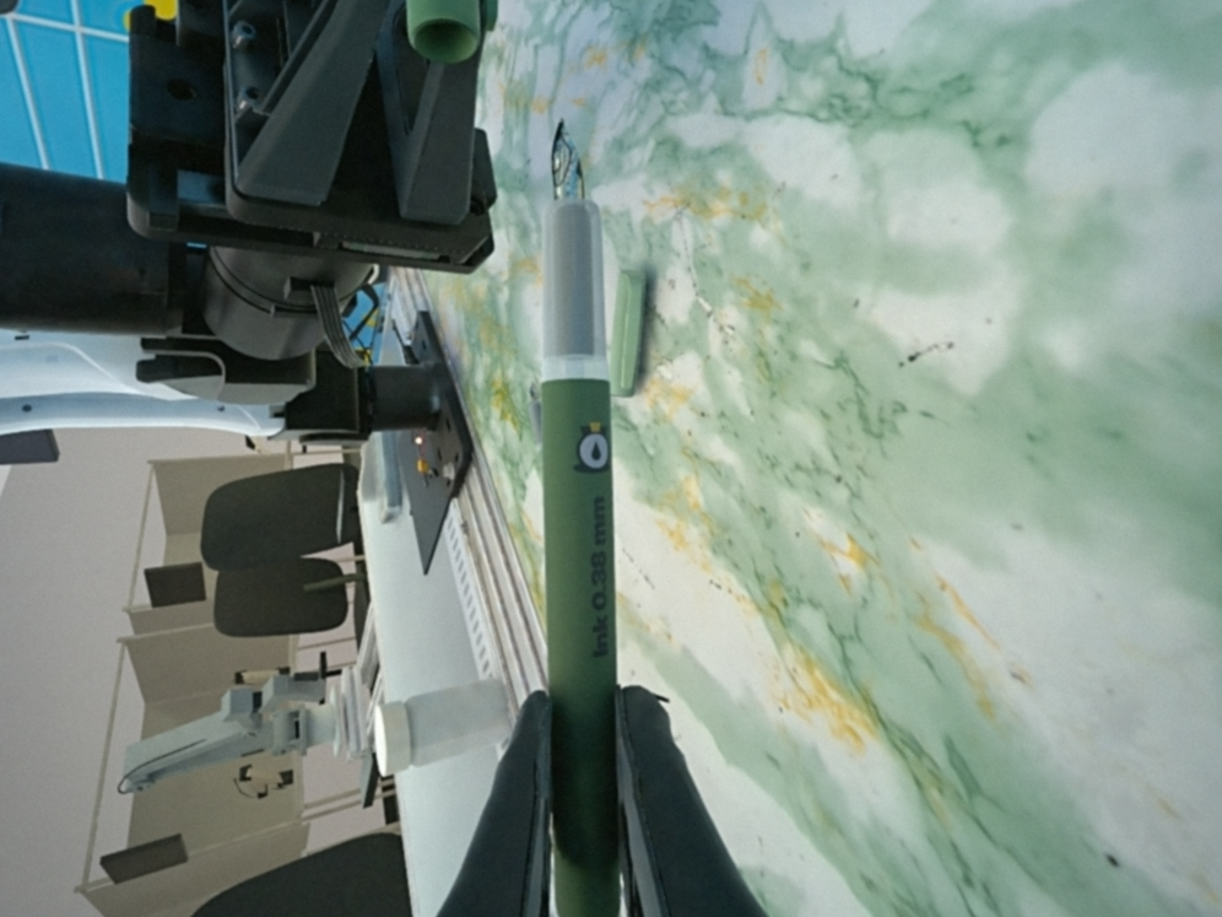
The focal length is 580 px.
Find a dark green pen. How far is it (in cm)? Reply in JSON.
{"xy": [590, 800], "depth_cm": 8.4}
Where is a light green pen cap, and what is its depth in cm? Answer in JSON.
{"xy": [618, 376], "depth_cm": 26.7}
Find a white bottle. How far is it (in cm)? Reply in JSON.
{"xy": [428, 717], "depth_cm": 39.2}
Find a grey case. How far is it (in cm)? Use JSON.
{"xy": [384, 449], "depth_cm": 74.9}
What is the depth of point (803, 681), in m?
0.190
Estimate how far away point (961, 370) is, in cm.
14.7
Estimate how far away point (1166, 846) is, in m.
0.114
